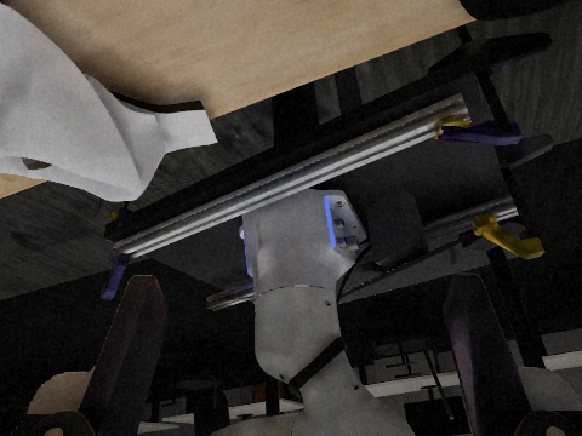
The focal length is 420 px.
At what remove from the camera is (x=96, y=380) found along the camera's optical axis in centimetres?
9.7

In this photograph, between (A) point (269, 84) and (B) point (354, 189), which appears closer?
(A) point (269, 84)

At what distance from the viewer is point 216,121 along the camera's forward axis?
188.9 cm

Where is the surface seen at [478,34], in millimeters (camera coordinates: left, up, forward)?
(-720, 706, 1585)

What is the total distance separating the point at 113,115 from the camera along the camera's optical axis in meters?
0.42

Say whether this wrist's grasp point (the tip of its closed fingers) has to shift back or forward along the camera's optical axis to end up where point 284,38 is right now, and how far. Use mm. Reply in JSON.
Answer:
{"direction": "forward", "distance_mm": 271}

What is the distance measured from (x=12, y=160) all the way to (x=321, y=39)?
38.0cm

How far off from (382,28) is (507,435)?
39.0 centimetres

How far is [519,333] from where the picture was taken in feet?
2.23

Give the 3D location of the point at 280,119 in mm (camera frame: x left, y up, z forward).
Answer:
(18, 182, 774)

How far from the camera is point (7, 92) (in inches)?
14.99

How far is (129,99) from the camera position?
1.444 feet

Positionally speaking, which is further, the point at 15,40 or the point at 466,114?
the point at 466,114

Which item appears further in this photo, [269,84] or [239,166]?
[239,166]

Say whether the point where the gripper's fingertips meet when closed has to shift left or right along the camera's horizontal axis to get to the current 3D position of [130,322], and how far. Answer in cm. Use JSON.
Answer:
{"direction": "left", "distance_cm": 4.5}

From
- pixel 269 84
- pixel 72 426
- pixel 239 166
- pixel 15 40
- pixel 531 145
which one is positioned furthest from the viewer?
pixel 531 145

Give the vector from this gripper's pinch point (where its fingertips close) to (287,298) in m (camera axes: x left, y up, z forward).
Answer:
(0.008, -0.085, 0.381)

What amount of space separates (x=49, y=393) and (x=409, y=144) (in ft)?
1.48

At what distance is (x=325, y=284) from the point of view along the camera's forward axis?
543 millimetres

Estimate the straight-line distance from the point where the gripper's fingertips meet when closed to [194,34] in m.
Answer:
0.34

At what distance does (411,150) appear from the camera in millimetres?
551

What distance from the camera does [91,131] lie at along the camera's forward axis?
405 millimetres

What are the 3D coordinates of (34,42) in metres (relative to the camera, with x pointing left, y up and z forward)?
(0.217, 0.148, 0.365)

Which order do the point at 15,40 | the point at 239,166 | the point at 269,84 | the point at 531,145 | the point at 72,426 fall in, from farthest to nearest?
the point at 531,145 > the point at 239,166 > the point at 269,84 > the point at 15,40 > the point at 72,426

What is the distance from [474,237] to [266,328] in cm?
40.1

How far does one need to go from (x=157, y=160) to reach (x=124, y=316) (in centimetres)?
39.0

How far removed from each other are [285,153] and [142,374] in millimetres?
454
